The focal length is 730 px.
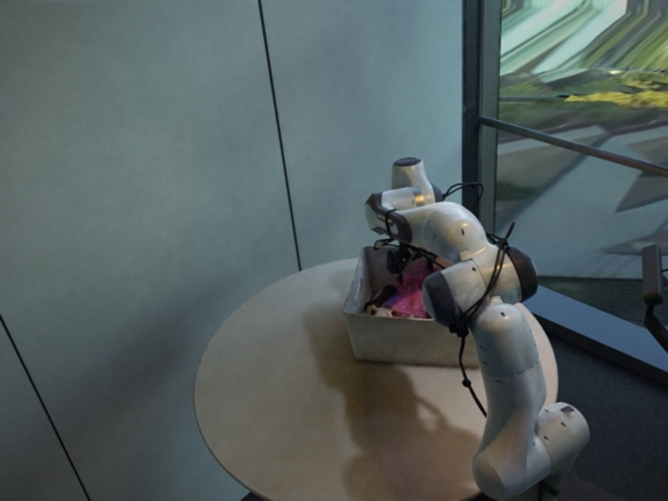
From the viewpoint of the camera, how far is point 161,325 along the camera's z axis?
7.310ft

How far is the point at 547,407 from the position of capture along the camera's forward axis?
1424mm

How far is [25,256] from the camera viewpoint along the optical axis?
5.937ft

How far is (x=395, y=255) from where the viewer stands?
1868 millimetres

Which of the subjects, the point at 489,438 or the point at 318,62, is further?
the point at 318,62

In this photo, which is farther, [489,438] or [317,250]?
[317,250]

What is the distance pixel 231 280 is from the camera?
7.840 ft

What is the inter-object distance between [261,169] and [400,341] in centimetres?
79.9

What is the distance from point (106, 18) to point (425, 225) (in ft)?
3.042

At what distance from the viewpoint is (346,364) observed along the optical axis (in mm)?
1878

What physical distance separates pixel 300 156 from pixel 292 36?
0.397 meters

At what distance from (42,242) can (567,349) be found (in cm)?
241.6

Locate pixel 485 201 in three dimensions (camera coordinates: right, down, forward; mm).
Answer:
(728, -233, 3519)

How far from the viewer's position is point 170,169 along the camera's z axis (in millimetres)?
2049

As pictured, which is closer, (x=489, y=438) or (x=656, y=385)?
(x=489, y=438)

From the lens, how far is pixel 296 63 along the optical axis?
2268 millimetres

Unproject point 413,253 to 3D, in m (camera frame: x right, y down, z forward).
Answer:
(0.194, 0.007, 1.779)

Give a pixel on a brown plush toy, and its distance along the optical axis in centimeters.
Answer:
(386, 293), 192.7 centimeters
